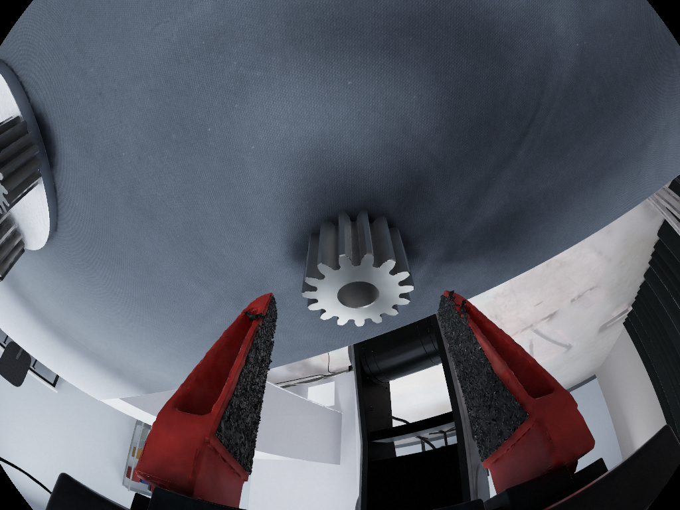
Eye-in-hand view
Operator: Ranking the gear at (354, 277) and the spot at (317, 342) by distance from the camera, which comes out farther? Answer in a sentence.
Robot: It's the spot at (317, 342).
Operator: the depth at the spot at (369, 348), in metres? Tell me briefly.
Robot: Somewhere near 0.478 m.
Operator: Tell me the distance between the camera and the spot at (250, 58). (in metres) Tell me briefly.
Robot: Looks like 0.067 m.
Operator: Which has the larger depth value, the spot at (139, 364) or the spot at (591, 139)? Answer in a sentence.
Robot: I'd go with the spot at (139, 364).
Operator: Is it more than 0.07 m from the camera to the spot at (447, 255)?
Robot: yes
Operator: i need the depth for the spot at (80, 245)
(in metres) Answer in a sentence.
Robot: It's 0.116 m away.
